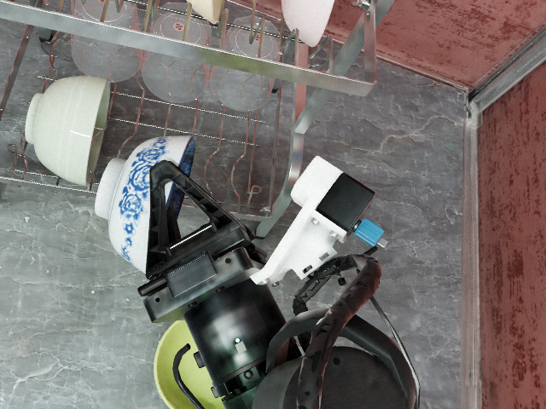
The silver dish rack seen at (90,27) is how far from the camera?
25.8 centimetres
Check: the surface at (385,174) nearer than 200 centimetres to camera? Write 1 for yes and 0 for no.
1
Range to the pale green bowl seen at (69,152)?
42.9 centimetres
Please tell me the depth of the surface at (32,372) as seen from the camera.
46.7 centimetres
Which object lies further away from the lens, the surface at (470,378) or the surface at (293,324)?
the surface at (470,378)
